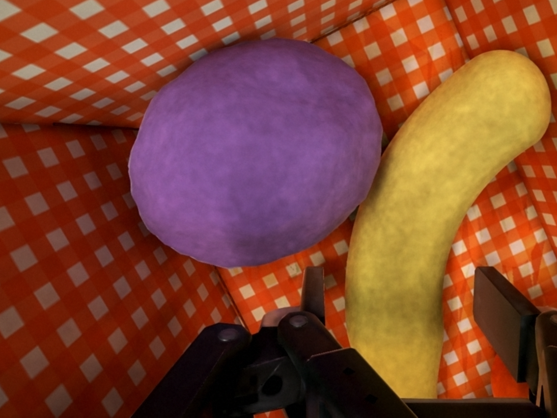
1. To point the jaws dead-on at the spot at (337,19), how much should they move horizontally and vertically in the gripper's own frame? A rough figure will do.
2 cm left, 10 cm up
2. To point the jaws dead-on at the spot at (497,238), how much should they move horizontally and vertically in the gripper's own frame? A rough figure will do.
4 cm right, 1 cm up
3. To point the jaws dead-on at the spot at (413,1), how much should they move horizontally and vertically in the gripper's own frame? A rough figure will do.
1 cm right, 11 cm up
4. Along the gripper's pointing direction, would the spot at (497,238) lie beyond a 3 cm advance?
no
